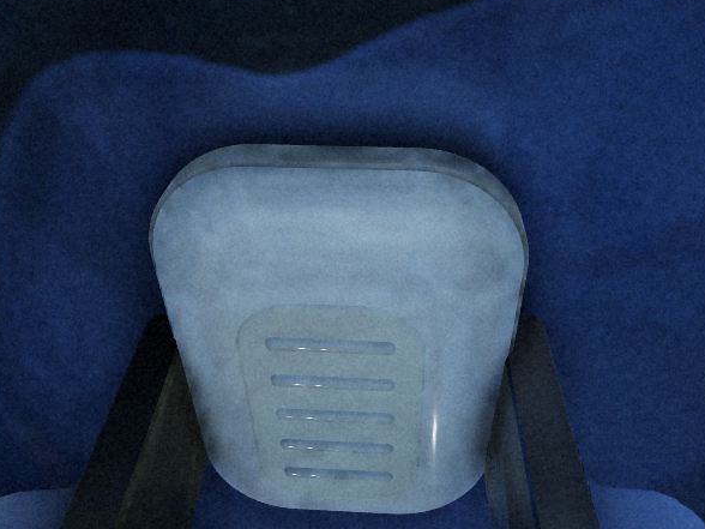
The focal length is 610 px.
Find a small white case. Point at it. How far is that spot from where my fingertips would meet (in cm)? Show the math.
Where the fingertips would meet: pixel (347, 351), depth ≈ 9.6 cm
Small white case: pixel (306, 302), depth ≈ 6.6 cm
Forward = object depth - fingertip depth = 6.6 - 9.6 = -3.0 cm
Right of the fingertips ≈ -0.3 cm
Down from the fingertips ≈ -0.9 cm
Straight-line distance = sqrt(forward^2 + right^2 + down^2) = sqrt((-3.0)^2 + (-0.3)^2 + (-0.9)^2) = 3.1 cm
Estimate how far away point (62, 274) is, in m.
0.089
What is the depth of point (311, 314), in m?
0.067
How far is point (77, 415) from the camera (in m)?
0.104
